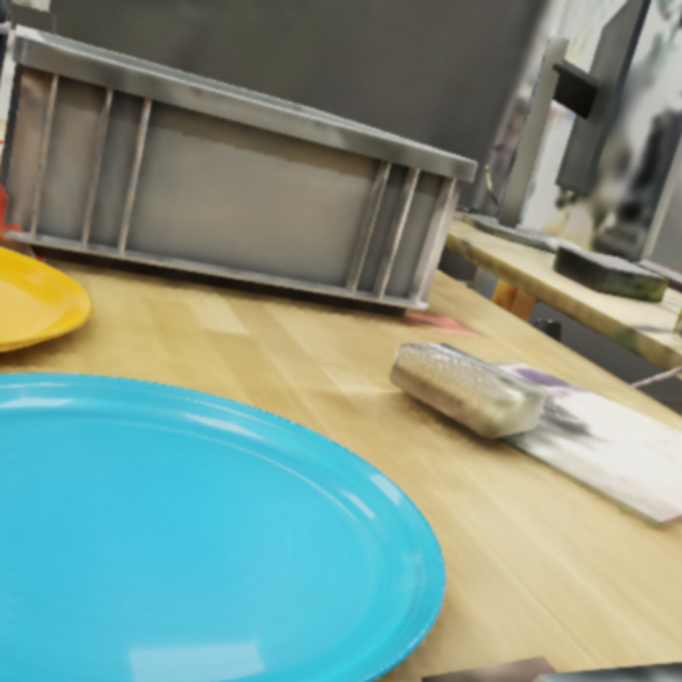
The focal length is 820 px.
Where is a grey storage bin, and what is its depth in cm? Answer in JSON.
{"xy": [347, 231], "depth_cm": 55.3}
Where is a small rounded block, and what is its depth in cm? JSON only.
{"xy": [476, 403], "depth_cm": 37.9}
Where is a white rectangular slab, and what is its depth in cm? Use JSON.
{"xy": [614, 447], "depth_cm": 42.5}
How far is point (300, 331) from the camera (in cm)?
48.8
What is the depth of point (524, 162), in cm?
149.9
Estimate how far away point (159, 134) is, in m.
0.482
